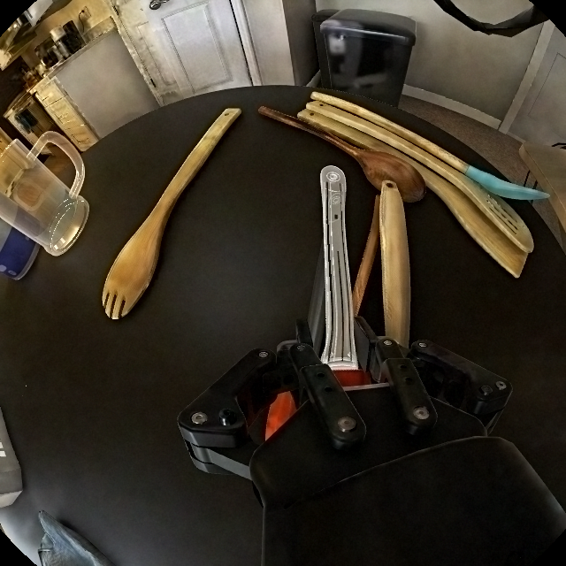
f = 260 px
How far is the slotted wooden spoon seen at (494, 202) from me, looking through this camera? Approx. 19.3 cm
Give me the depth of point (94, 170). Approx. 31.4 cm
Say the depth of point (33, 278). Approx. 25.9 cm
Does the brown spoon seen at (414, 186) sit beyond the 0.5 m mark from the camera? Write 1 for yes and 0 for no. 0
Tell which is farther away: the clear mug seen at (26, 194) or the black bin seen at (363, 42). The black bin
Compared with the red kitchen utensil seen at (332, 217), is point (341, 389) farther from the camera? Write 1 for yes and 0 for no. 0
